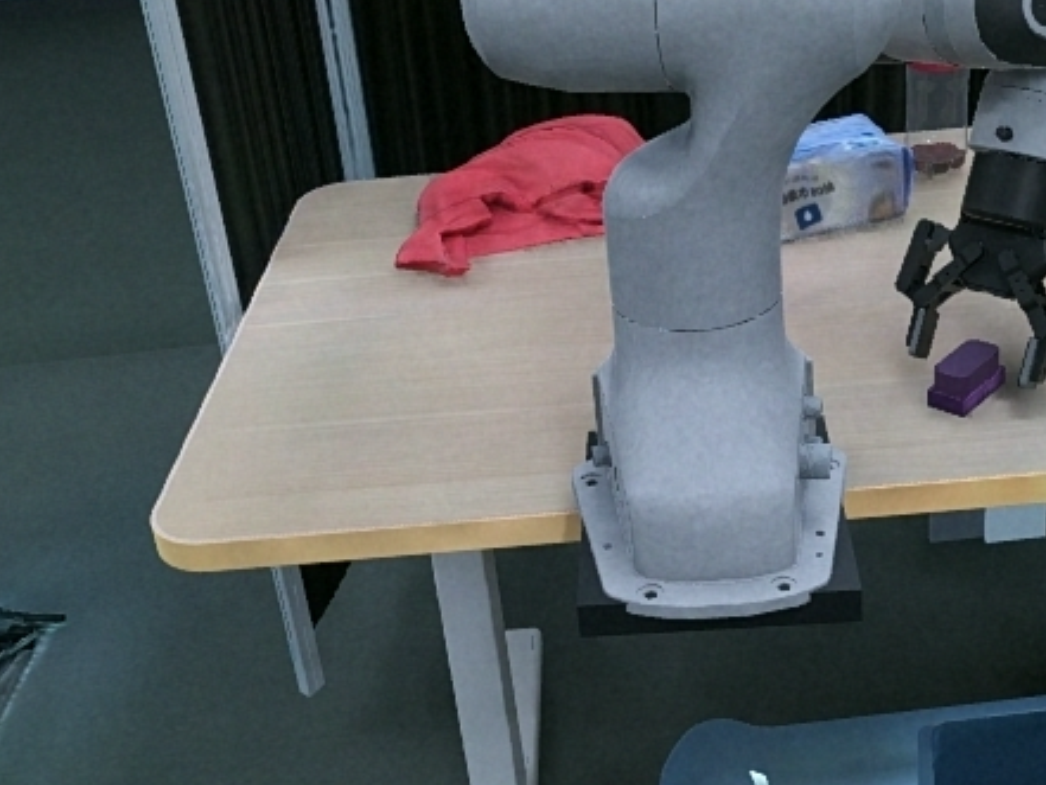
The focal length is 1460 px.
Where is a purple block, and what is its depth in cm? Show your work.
Position in the image: (973, 373)
Opposite edges: (930, 407), (998, 349)
Span in pixels = √((998 − 930)² + (407 − 349)²) = 89 px
True span ≈ 6.8 cm
Depth = focal length × true span / span in pixels = 1460 × 6.8 / 89 = 111.6 cm
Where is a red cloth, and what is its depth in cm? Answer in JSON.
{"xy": [504, 212], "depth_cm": 146.2}
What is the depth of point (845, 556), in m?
0.900
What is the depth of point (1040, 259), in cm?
106.2
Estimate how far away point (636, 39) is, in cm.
81.6
